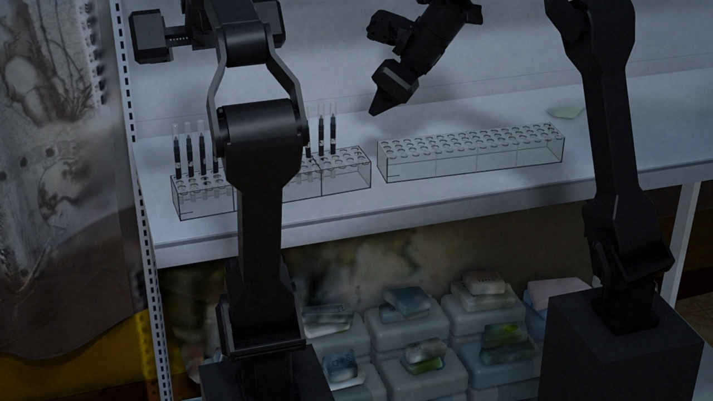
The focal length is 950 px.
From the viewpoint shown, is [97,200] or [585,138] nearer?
[585,138]

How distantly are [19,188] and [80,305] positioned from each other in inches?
12.47

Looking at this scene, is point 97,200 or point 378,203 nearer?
point 378,203

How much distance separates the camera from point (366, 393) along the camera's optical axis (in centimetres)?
181.4

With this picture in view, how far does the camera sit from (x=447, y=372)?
6.122 ft

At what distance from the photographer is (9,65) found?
1551mm

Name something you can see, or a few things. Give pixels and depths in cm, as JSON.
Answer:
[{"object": "tissue pack", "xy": [318, 330], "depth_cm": 186.6}, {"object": "pen", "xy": [331, 125], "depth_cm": 146.4}, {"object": "empty clear display holder", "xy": [461, 159], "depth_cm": 151.6}]

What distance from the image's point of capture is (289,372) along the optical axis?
106.0 centimetres

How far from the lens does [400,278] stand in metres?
1.956

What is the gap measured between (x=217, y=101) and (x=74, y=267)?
44.5cm

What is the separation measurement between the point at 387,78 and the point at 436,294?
78.6cm

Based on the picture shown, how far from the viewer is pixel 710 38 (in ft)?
6.214

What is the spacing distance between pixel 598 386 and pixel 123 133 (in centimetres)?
99.7

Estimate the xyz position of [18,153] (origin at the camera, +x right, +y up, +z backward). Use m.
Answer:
(-0.575, 0.080, -1.612)

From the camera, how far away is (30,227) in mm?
1663

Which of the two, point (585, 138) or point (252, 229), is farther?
point (585, 138)

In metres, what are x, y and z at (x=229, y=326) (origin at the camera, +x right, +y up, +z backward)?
(-0.136, -0.135, -1.017)

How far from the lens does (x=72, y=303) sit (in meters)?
1.823
